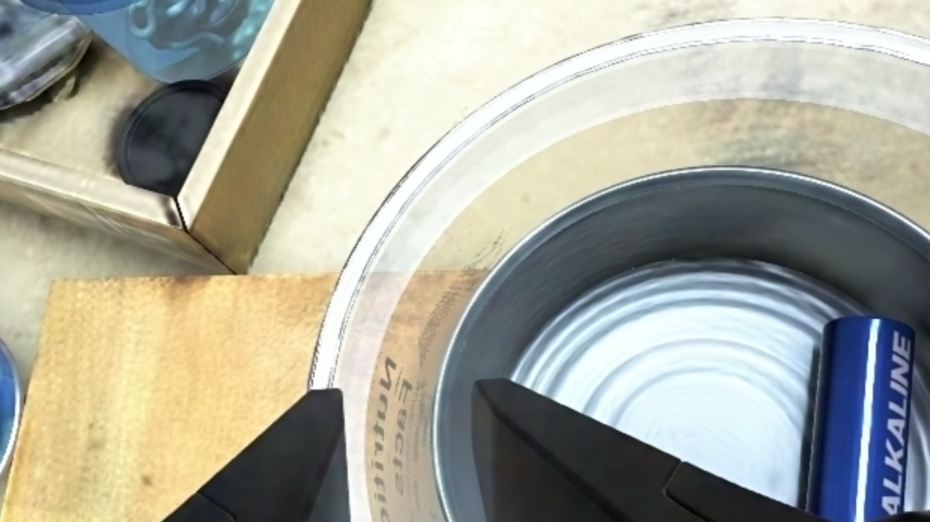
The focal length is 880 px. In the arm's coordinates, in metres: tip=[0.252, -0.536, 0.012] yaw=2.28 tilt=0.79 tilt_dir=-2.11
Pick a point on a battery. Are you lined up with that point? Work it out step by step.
Battery: at (873, 348)
Spot straight below the gripper: (499, 504)
Offset right in the image ≈ 0.068 m
Offset up in the image ≈ 0.014 m
Image right, in the arm's axes = (cos(yaw), sin(yaw)) = (cos(2.28), sin(2.28)) = (-0.651, 0.759)
Image up, in the arm's axes = (-sin(yaw), cos(yaw)) = (-0.759, -0.651)
Move = offset right · image right + offset up · image up = 0.068 · (-0.651, 0.759) + 0.014 · (-0.759, -0.651) = (-0.055, 0.042) m
New position = tip + move = (0.252, -0.536) + (-0.055, 0.042) = (0.197, -0.494) m
Length of the move = √((-0.055)² + 0.042²) = 0.069 m
Lined up (within 0.02 m)? 0.069 ≥ 0.02, so no
